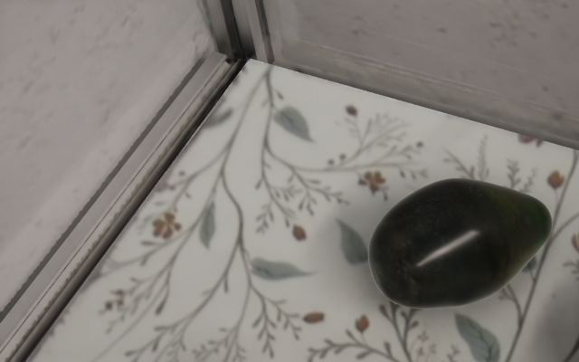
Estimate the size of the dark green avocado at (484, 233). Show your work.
True size ≈ 8.9 cm
Edge pixels: (369, 263), (551, 217)
Apparent size = sqrt((551 - 369)^2 + (263 - 217)^2) = 188 px
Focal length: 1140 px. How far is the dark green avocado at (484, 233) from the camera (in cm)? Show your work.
Depth = focal length * true size / apparent size = 1140 * 8.9 / 188 = 54.0 cm
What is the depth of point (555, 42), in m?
0.629
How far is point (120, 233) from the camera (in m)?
0.594
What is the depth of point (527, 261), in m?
0.524
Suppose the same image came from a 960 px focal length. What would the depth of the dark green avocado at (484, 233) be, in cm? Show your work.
Depth = focal length * true size / apparent size = 960 * 8.9 / 188 = 45.4 cm
